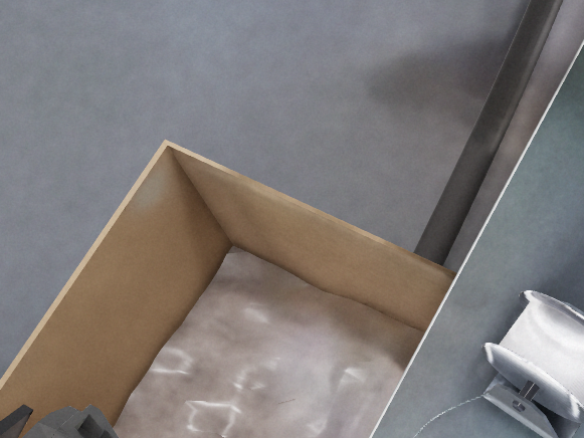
distance the long dark grey bar at (523, 51) to the surface at (139, 325):
0.68 m
distance the wire spool at (549, 350) to the surface at (561, 422):
0.08 m
distance the surface at (117, 122) to the surface at (304, 310):
0.58 m
distance the surface at (240, 291) to the surface at (343, 275):
0.14 m
measured depth of the long dark grey bar at (523, 51):
1.61 m
more distant of the surface at (561, 422) / the surface at (77, 128):
the surface at (77, 128)
the wire spool at (549, 350) distance from lens:
0.66 m
